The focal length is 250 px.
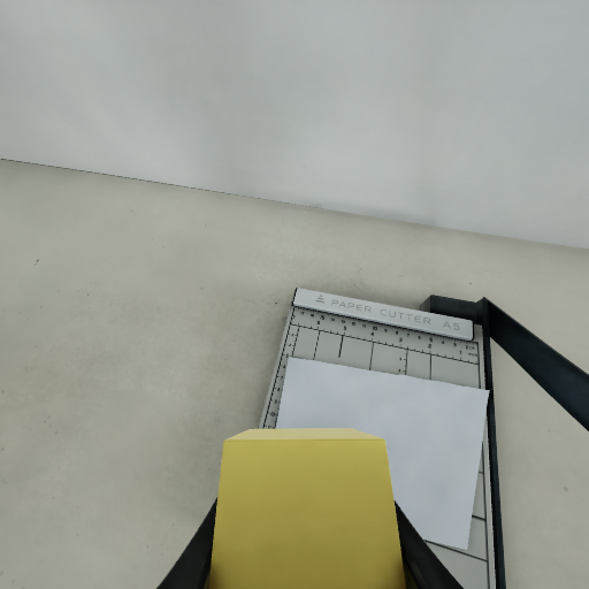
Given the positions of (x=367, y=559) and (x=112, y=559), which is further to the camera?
(x=112, y=559)

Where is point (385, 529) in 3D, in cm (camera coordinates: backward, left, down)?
(-8.0, -3.0, 7.7)

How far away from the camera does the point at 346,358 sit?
222mm

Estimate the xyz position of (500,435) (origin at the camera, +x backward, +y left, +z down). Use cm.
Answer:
(-21.8, -18.4, 12.5)

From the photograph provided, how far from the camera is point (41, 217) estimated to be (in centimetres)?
37.1

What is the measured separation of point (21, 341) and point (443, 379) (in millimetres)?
461

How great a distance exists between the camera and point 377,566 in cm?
7.6

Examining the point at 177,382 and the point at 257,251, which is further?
the point at 257,251

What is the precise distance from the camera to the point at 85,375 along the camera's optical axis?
0.885 feet

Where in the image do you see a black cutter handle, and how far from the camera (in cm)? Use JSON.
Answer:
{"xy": [558, 384], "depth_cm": 15.0}

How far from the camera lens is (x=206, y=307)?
0.290 metres

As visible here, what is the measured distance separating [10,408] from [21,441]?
1.56 inches

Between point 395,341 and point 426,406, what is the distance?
0.186 ft

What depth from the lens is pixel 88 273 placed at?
324 millimetres

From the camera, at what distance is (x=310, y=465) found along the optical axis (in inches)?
3.45

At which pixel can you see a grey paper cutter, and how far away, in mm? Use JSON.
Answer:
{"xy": [331, 323], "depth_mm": 236}

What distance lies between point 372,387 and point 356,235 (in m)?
0.187

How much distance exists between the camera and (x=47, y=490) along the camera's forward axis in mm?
230

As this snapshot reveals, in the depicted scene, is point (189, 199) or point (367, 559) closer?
point (367, 559)
